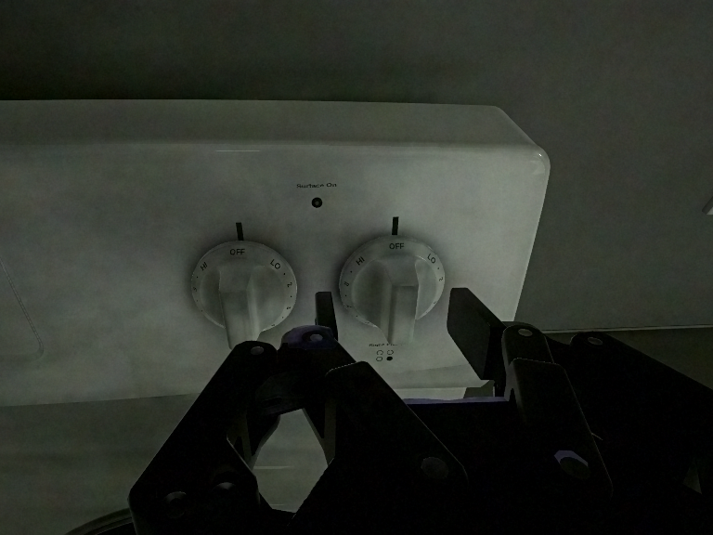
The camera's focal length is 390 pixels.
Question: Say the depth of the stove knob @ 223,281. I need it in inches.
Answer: 6.4

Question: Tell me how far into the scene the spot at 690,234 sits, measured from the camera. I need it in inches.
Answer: 14.2

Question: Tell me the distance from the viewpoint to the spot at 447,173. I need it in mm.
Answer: 178

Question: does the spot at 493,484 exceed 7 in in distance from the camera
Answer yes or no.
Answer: No.

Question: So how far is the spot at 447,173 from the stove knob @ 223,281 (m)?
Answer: 0.110

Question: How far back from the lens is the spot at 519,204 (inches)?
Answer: 7.5

